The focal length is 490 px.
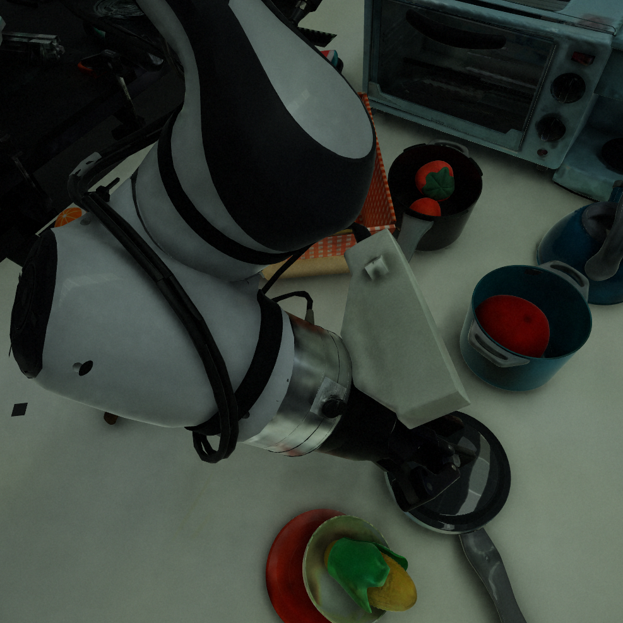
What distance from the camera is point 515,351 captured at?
0.475 meters

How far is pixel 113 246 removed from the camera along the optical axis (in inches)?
9.30

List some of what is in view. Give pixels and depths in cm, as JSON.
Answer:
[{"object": "frying pan", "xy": [491, 571], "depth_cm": 40.4}, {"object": "blue pot", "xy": [517, 373], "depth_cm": 47.9}]

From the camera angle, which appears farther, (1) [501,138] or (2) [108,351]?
(1) [501,138]

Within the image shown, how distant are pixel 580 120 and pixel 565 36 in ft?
0.334

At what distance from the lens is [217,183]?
0.739 ft

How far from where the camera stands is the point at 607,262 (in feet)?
1.712

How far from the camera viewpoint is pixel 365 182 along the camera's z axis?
0.796 feet

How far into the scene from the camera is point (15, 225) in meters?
1.067

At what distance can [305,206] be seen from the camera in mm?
223

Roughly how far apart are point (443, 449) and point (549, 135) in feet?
1.539

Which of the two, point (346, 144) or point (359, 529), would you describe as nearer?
point (346, 144)

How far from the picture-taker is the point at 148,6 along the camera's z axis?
22.6 cm

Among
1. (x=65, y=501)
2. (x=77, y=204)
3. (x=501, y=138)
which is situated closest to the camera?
(x=77, y=204)

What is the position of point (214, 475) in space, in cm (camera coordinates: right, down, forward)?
(-9.7, 16.4, 48.5)

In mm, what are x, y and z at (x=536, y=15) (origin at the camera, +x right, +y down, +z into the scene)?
(267, -352, 580)

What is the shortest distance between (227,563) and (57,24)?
96.6 cm

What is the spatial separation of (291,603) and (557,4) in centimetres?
74.6
